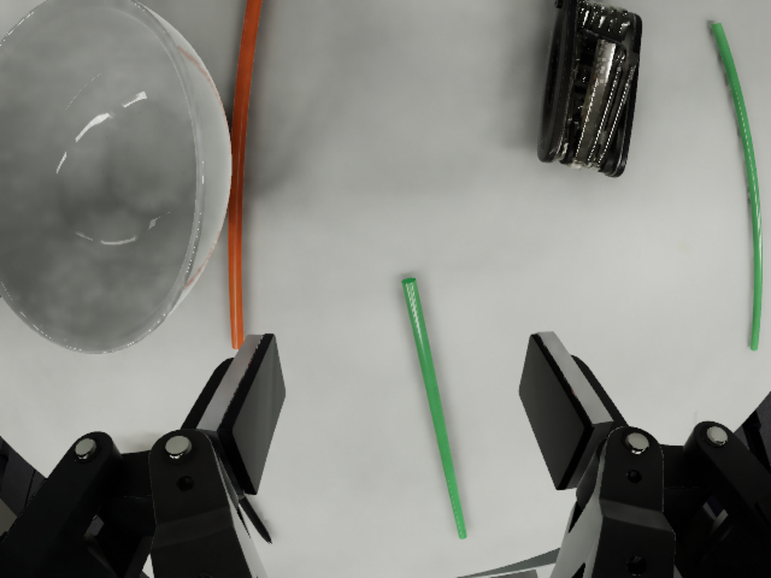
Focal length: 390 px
<question>The pen @ (260, 526) is the target. How far do I shift sideways and vertically to align?</question>
<answer>Translate 0.117 metres left and 0.253 metres down.</answer>
<question>After going 0.043 metres forward, am I still short of the orange stick @ (235, 301)?</question>
<answer>Yep</answer>
<question>How far must the end effector travel sideways and vertically to aim directly at the green stick @ (719, 40)?</question>
<answer>Slide 0.195 metres right and 0.141 metres up.</answer>
